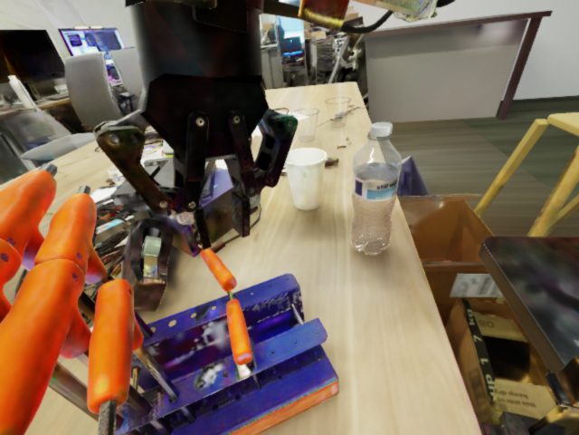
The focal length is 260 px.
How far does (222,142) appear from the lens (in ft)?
0.600

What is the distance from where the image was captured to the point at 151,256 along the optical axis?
40.1 cm

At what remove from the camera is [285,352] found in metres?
0.229

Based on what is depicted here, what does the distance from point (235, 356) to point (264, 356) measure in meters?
0.045

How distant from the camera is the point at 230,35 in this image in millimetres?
134

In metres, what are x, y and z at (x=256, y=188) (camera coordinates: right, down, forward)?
(-0.027, -0.024, 0.213)

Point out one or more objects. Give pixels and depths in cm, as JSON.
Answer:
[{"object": "black tape dispenser", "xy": [154, 258], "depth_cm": 40.1}, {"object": "orange handled small tools", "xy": [222, 273], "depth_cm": 23.9}, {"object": "clear plastic cup", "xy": [340, 112], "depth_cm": 94.6}, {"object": "white cup", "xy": [310, 167], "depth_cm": 48.9}, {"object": "small water bottle", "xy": [374, 227], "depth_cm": 39.0}]

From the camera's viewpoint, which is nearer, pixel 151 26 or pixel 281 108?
pixel 151 26

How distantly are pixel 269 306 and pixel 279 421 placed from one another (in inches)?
4.14

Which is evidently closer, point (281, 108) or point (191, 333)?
point (191, 333)

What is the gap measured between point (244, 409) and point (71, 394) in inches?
5.43

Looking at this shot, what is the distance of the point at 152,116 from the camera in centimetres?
15.2

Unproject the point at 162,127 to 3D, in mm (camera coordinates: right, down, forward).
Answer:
(-77, -54, 158)

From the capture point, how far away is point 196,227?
8.00 inches

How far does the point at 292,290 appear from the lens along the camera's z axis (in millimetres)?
287

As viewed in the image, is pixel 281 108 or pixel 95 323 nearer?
pixel 95 323

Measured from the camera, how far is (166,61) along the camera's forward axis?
0.444 ft

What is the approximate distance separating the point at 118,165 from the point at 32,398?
11.1 cm
